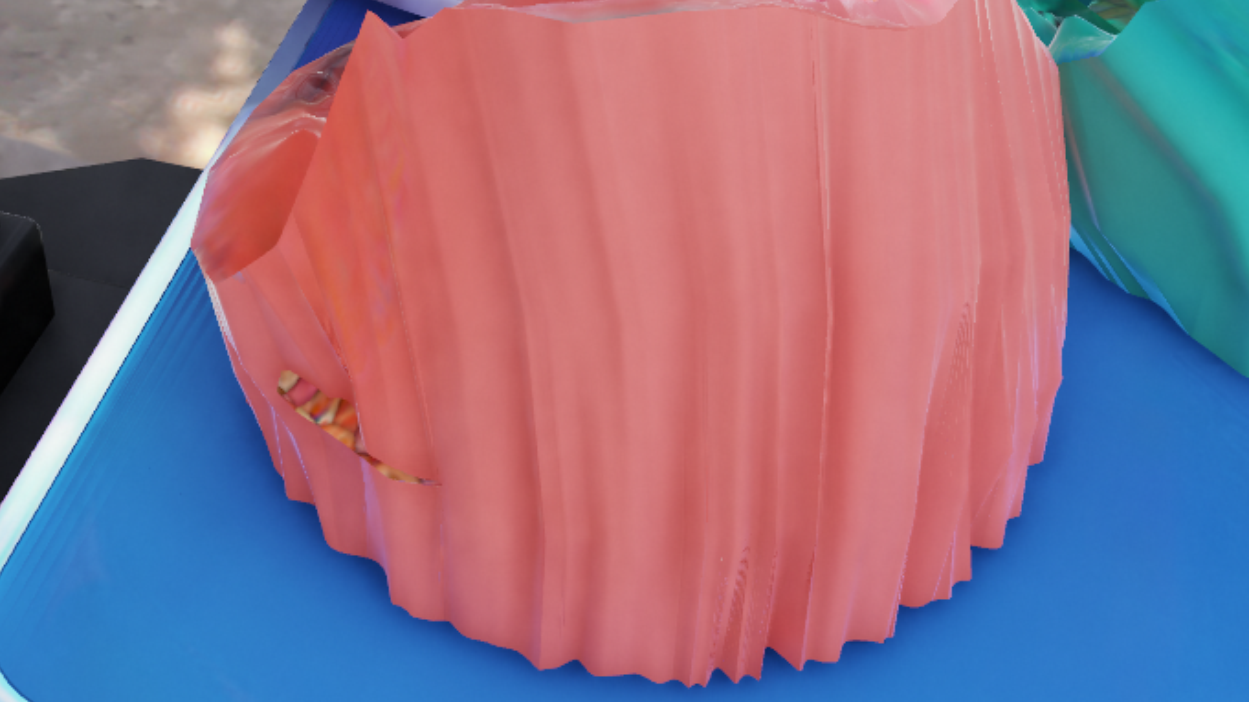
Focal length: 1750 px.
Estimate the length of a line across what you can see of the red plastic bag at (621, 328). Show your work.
True size ≈ 26.0 cm
Endpoints: (269, 452), (1067, 173)
Apparent size = √((1067 − 269)² + (452 − 173)²) = 845 px
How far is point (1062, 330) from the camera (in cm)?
56.6
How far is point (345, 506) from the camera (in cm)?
53.5
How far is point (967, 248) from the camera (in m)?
0.481
